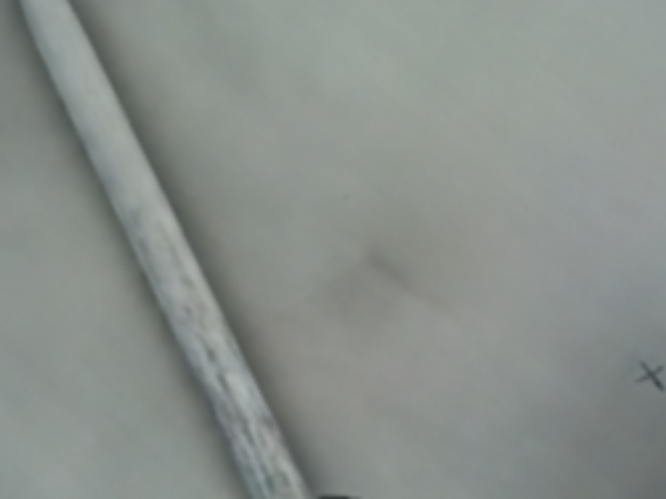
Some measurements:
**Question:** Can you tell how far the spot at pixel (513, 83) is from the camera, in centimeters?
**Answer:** Around 25.2 cm.

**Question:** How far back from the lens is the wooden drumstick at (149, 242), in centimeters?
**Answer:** It's 25.3 cm away.

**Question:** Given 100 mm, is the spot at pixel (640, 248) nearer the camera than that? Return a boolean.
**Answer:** False

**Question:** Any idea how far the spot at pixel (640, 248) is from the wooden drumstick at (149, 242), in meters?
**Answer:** approx 0.143 m

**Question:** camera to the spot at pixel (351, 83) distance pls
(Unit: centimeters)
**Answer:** Close to 26.3 cm.

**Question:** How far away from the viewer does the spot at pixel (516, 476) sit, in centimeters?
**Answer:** Estimated at 23.5 cm.

